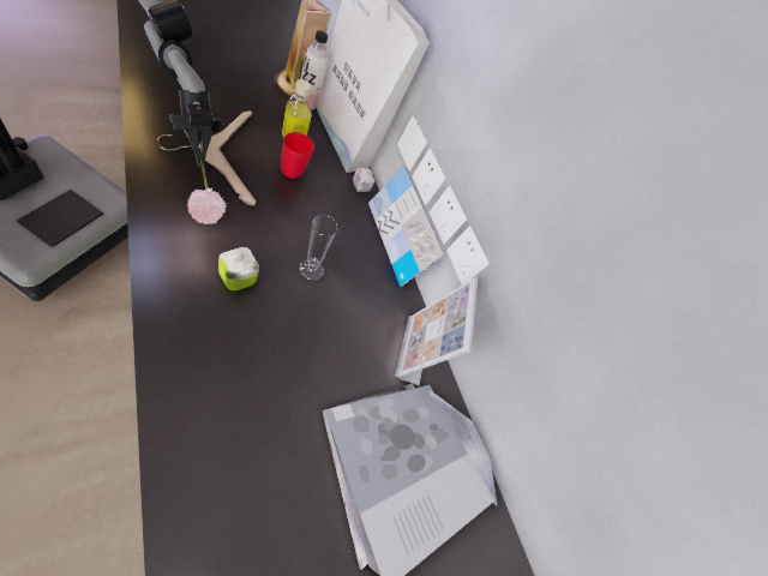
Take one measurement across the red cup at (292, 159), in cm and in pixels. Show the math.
Physical span ≈ 10.5 cm
Edges: (287, 176), (302, 133)
Apparent span = √((302 − 287)² + (176 − 133)²) = 46 px
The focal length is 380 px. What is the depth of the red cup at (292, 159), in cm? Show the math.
Distance = focal length × physical span ÷ apparent span = 380 × 10.5 ÷ 46 = 86.7 cm
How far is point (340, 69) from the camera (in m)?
0.95
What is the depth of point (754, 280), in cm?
37.4
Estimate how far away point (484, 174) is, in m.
0.68
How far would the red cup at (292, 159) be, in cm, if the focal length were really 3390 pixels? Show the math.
Distance = focal length × physical span ÷ apparent span = 3390 × 10.5 ÷ 46 = 773.8 cm
